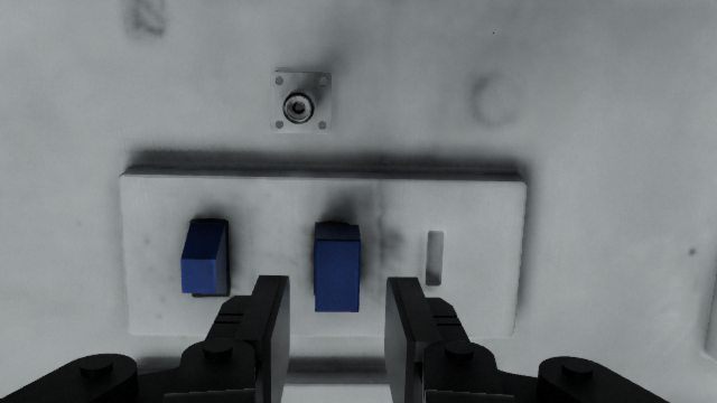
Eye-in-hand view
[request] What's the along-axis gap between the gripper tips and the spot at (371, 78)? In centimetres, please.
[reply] 5.4cm
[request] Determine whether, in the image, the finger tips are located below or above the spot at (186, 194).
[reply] below
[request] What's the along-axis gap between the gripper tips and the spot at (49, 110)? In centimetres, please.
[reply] 5.4cm
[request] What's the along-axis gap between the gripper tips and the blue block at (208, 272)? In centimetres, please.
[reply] 2.9cm
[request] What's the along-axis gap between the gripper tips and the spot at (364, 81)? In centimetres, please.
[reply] 5.4cm
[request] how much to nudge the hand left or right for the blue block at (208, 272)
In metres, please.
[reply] left: 0.034m
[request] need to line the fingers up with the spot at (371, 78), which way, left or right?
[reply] right
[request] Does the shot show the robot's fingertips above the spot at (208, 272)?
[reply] no
